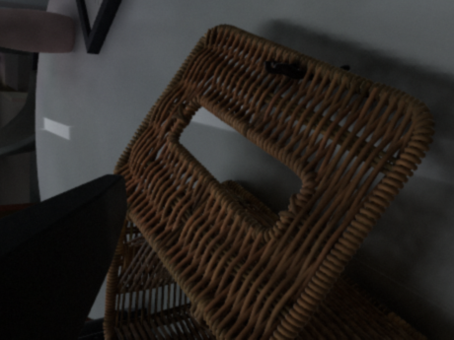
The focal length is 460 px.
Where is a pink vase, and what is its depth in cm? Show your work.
Position in the image: (59, 29)
Edge pixels: (30, 52), (34, 10)
Span in pixels = √((34 − 30)² + (52 − 10)²) = 42 px
True span ≈ 6.0 cm
Distance from the camera = focal length × true span ÷ span in pixels = 460 × 6.0 ÷ 42 = 65.7 cm
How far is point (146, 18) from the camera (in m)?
0.485
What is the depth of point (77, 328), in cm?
9.0
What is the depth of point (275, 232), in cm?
20.1
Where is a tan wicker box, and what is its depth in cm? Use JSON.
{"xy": [274, 299], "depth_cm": 18.9}
